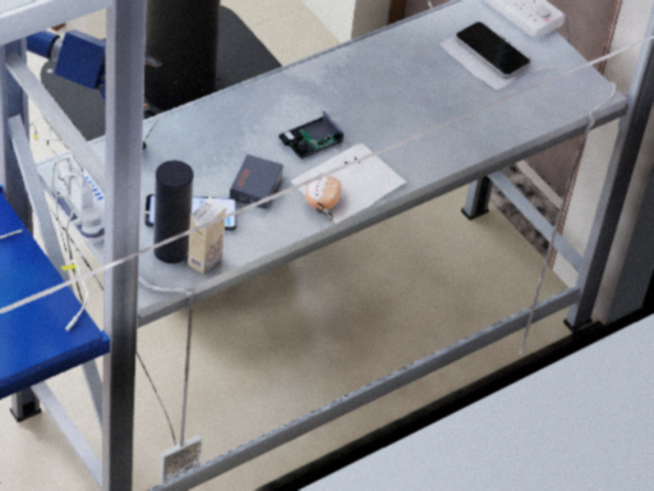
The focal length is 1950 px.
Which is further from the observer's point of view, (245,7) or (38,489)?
(245,7)

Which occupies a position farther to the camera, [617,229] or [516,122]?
[617,229]

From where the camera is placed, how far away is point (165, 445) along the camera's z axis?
158.70 inches

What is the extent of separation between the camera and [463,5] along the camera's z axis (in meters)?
3.956

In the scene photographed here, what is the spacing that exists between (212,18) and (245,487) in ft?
3.150

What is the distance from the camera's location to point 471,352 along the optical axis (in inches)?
162.76

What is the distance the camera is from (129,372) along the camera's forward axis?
3435mm

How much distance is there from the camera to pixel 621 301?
4318 millimetres

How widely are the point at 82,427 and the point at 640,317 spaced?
1300 mm

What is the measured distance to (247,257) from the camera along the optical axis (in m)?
3.447

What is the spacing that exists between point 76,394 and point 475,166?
102.8 centimetres

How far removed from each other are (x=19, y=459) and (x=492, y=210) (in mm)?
1282

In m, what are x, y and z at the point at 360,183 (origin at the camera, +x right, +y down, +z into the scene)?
(0.062, -0.114, 3.591)

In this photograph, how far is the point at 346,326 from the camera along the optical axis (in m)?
4.288

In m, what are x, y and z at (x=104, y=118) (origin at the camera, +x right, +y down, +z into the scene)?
(-0.471, -0.269, 4.120)

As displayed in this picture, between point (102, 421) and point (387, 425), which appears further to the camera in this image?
point (387, 425)

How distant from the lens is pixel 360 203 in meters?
3.556
